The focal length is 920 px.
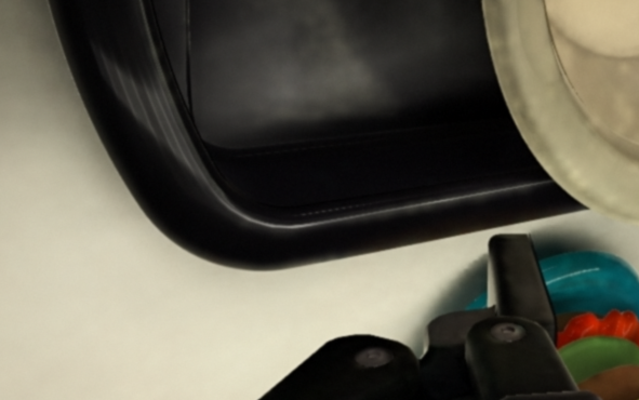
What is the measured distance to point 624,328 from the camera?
250 millimetres

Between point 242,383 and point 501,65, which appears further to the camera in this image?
point 242,383

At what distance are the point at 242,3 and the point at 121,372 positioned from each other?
0.285 feet

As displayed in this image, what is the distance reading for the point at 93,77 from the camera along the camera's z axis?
155mm

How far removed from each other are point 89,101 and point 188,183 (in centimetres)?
2.2

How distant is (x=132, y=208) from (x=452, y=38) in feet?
0.274

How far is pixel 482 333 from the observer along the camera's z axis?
0.403ft

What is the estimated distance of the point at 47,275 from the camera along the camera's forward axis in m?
0.196

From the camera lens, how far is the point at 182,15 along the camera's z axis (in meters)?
0.162

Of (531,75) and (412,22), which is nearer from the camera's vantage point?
(531,75)

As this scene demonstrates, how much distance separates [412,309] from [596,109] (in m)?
0.072

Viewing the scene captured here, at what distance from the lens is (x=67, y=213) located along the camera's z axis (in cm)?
19.3

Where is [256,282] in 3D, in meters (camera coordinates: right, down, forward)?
(-0.015, 0.020, 0.221)

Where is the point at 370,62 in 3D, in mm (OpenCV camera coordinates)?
(12, -31, 210)

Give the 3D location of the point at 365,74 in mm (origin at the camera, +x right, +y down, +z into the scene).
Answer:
(11, -29, 211)

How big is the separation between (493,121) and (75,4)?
0.118m

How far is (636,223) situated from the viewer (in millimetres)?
217

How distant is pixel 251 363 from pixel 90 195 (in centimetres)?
6.1

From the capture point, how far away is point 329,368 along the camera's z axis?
0.385 feet

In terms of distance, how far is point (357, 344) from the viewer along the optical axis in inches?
4.84
